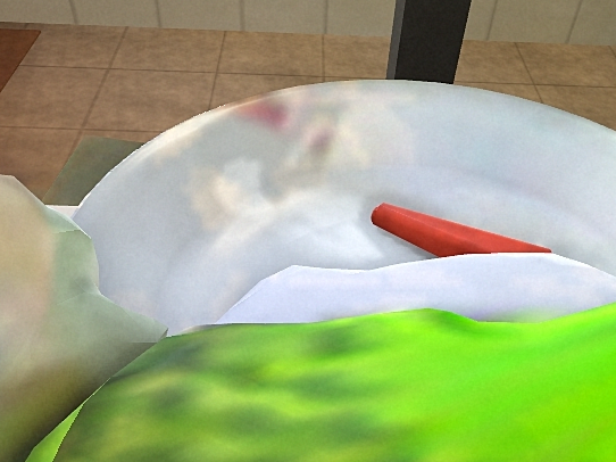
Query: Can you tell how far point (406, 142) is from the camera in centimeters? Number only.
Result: 22.2
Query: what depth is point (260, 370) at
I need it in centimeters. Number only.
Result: 12.5
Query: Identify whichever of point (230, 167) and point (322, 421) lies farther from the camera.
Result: point (230, 167)
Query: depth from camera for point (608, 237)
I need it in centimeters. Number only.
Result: 19.6
